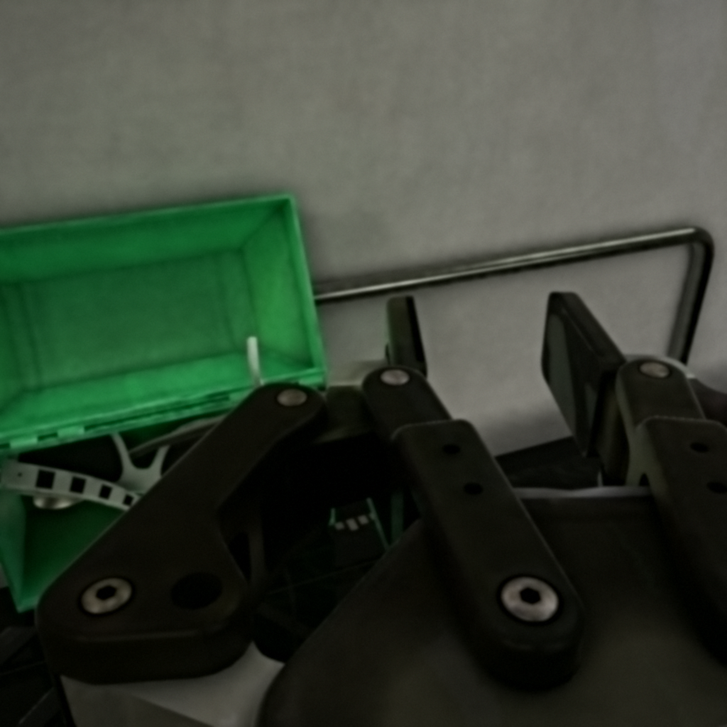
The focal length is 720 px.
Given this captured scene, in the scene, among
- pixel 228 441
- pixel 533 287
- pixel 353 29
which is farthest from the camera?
pixel 533 287

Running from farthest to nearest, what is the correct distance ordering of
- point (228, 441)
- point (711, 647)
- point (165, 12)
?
point (165, 12)
point (228, 441)
point (711, 647)

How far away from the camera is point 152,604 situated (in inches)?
3.19

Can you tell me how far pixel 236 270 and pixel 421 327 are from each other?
0.114 meters

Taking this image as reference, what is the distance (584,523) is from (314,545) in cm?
25.1

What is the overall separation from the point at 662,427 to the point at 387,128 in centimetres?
25.0

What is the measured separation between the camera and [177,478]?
0.101 meters

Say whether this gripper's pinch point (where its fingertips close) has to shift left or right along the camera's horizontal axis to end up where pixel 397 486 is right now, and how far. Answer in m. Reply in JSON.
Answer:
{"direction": "left", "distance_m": 0.022}

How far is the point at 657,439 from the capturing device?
101 millimetres

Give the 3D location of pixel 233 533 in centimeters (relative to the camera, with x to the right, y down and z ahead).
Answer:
(-1.8, 2.4, 10.1)

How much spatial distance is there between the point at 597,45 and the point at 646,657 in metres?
0.334

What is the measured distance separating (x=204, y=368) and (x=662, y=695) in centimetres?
24.9

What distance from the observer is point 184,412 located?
0.908 ft

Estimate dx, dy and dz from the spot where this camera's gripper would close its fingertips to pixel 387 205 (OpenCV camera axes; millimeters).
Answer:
(-16, -67, 168)

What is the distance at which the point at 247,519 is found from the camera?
0.343ft

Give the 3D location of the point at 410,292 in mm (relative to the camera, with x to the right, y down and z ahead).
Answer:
(24, -36, 368)

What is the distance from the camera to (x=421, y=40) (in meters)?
0.310

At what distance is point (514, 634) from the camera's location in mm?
71

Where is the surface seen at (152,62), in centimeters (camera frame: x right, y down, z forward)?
(-8.1, -11.6, 27.5)

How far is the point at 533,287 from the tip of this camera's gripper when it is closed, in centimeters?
23.7

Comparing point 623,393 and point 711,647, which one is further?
point 623,393

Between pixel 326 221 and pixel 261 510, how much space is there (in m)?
0.223

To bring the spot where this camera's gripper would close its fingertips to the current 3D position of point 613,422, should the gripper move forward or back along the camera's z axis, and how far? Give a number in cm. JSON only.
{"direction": "back", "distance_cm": 4.1}

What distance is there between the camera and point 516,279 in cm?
39.0

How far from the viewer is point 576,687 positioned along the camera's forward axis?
73mm

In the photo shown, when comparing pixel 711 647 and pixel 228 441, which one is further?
pixel 228 441

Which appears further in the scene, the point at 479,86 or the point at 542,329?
the point at 542,329
